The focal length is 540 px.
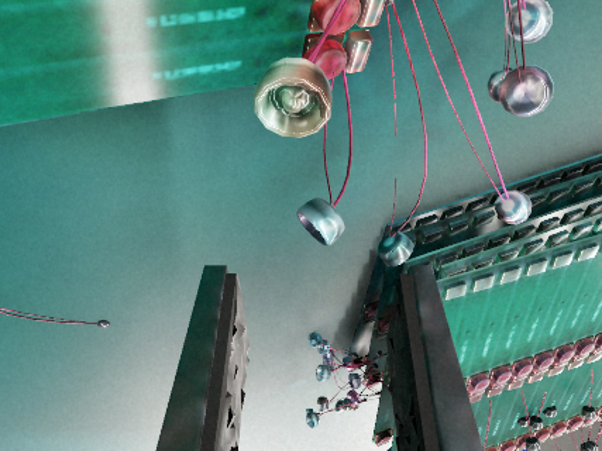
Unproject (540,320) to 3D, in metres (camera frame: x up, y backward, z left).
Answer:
(-0.040, -0.225, -0.100)

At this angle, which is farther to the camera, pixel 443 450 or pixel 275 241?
pixel 275 241

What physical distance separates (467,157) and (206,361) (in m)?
0.123

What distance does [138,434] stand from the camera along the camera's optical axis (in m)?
0.301

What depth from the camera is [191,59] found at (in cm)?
9.5

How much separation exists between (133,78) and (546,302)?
7.33 inches

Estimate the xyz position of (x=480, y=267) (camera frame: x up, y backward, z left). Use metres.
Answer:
(-0.015, -0.193, -0.064)

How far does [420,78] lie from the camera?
0.132 metres

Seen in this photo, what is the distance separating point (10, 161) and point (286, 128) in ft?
0.243

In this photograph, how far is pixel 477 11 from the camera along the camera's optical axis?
0.120m

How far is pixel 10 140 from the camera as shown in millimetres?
100

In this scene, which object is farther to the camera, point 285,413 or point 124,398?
point 285,413

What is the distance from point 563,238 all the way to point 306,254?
9.7 centimetres

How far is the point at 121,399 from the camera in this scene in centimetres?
24.2

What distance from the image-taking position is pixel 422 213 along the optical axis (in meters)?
0.198

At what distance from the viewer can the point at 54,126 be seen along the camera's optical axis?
10.1 cm

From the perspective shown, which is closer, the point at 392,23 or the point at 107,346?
the point at 392,23
